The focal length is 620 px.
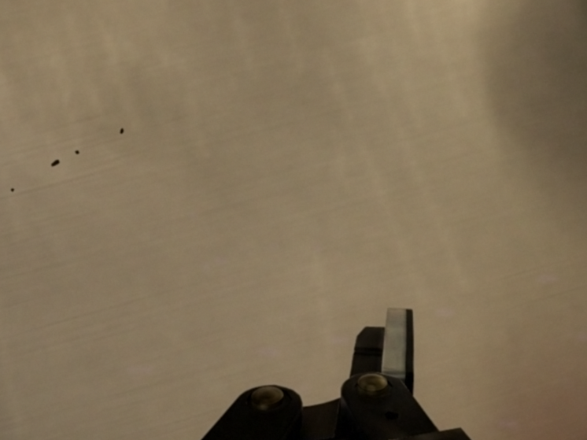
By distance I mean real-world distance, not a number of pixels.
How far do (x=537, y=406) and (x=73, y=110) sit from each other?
247 mm

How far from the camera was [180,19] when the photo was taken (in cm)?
24.6

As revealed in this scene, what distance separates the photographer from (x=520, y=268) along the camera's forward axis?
0.273 m

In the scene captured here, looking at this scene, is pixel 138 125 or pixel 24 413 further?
pixel 24 413

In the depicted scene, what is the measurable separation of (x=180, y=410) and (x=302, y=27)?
17.7 cm

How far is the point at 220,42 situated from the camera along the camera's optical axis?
0.812 ft

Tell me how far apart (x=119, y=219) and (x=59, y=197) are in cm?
2.5

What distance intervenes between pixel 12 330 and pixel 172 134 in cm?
10.9

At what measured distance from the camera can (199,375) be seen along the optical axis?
0.287 metres

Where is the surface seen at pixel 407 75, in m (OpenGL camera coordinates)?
(0.047, 0.060, -0.250)

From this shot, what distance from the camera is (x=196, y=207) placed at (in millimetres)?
266

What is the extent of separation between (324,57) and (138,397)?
170mm

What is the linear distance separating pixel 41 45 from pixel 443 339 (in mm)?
208

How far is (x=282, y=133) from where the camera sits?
25.7 cm

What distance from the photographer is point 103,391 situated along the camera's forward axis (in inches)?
11.37

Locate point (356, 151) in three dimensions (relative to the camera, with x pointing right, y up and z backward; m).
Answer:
(0.027, 0.029, -0.259)

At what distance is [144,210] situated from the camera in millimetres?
266

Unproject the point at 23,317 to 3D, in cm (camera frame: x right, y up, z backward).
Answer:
(-11.2, -4.1, -27.9)

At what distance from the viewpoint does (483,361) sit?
0.286 metres
